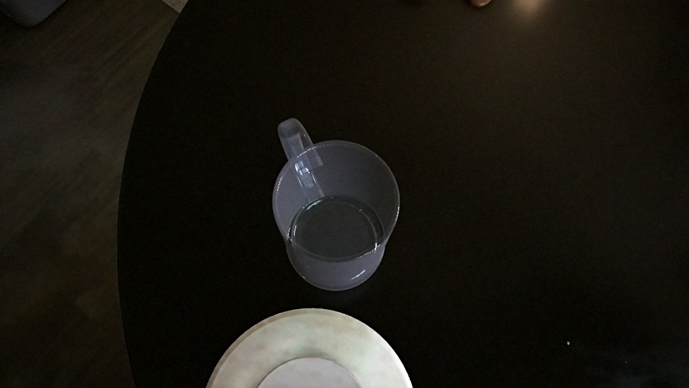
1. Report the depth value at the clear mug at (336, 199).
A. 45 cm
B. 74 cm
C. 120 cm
A.
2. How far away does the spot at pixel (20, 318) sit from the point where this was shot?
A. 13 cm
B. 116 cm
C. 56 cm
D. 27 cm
B.
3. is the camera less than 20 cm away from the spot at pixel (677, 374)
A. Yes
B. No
B.
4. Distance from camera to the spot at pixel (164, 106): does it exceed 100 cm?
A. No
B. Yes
A.
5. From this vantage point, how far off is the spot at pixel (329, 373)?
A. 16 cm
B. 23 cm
B.
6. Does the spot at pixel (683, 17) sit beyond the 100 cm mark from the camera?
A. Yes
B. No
B.
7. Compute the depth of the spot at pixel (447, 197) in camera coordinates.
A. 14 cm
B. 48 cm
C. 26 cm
B.
